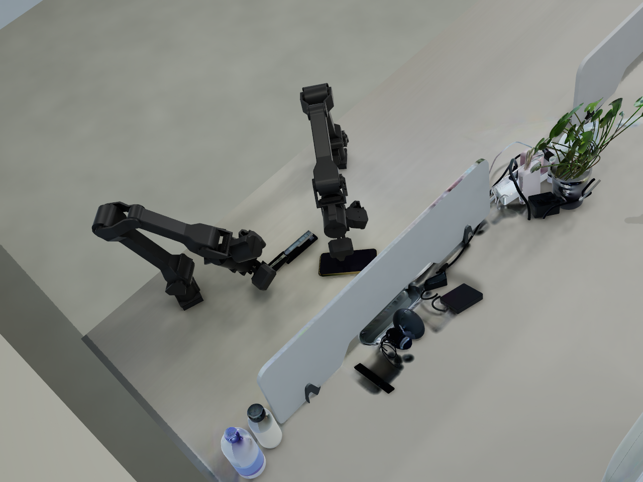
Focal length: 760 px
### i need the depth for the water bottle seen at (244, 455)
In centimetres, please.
approximately 169 centimetres

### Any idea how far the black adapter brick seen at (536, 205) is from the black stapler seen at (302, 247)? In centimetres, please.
approximately 66 centimetres

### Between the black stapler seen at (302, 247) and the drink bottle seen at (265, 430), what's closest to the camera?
the drink bottle

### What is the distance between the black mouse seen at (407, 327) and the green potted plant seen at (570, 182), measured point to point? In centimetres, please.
approximately 57 centimetres

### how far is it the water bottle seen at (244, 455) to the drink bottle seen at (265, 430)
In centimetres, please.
approximately 9 centimetres

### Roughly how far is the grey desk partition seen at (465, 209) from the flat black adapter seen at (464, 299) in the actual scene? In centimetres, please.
approximately 23 centimetres

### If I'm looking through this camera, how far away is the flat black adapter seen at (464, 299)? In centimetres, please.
approximately 195 centimetres

